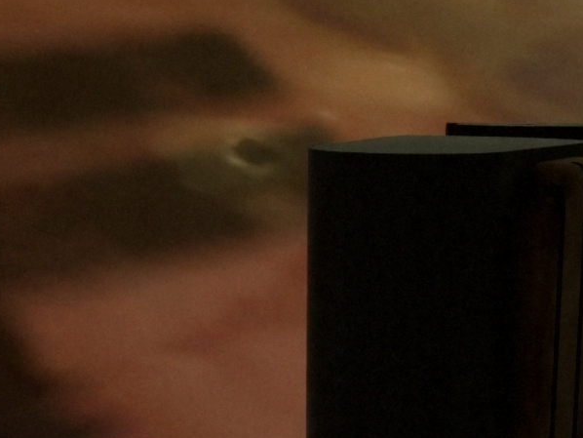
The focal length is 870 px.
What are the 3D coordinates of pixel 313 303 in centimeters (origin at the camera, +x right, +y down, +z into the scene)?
(0.1, 0.5, 4.8)

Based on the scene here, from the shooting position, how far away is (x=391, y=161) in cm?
4.4

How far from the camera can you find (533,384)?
4.7cm

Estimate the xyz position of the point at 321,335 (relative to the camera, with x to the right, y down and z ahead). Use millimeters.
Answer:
(2, 6, 47)

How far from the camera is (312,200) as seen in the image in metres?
0.048

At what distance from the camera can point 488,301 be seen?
4.6cm

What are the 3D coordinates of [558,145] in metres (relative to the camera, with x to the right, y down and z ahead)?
(0.016, -0.004, 0.052)

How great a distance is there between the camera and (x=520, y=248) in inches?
1.82

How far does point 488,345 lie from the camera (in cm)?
4.6

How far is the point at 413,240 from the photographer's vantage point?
0.044m

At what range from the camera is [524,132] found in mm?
66

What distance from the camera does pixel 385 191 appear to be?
0.044m

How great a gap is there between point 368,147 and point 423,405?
0.014m
